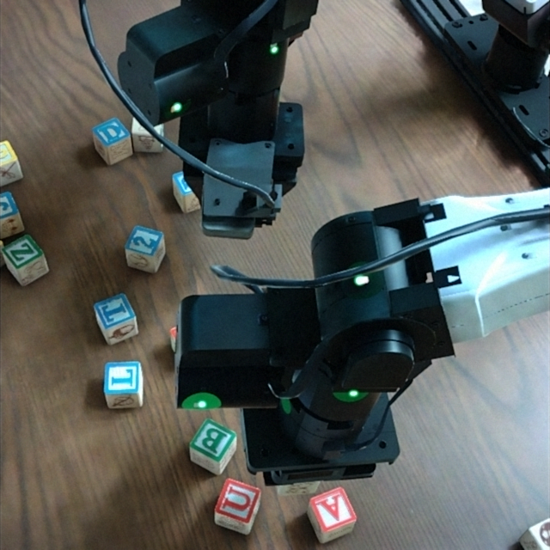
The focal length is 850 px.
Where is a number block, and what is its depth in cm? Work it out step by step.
Position in the image: (153, 247)
Edge pixels: (139, 269), (150, 229)
Apparent span = √((150 − 139)² + (269 − 229)²) = 41 px
True span ≈ 4.2 cm
Distance = focal length × true span ÷ apparent span = 850 × 4.2 ÷ 41 = 87.1 cm
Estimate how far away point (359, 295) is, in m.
0.415
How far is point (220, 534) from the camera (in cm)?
70.6
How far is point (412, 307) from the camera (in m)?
0.404
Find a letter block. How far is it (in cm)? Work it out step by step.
Position in the image: (117, 143)
Edge pixels: (103, 122), (121, 159)
Apparent span = √((121 − 103)² + (159 − 122)²) = 41 px
True span ≈ 4.3 cm
Distance = focal length × true span ÷ apparent span = 850 × 4.3 ÷ 41 = 89.1 cm
